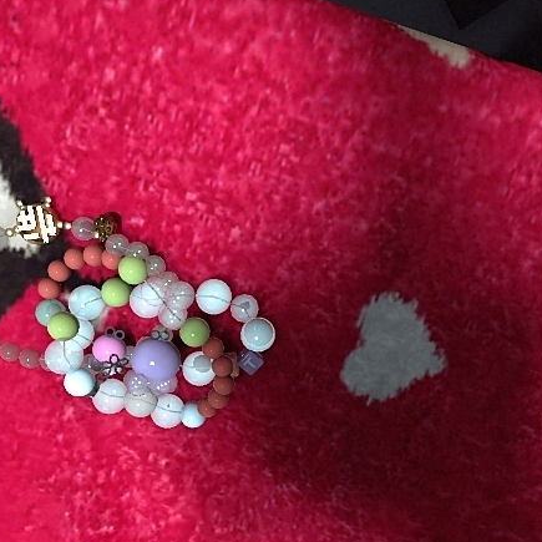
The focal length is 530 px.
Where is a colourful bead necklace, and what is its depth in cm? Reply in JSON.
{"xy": [89, 300], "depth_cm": 14.2}
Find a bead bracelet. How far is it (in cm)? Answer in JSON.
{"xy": [36, 217], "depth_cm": 14.3}
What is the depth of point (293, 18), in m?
0.136
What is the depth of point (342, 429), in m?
0.155
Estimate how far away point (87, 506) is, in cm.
15.8
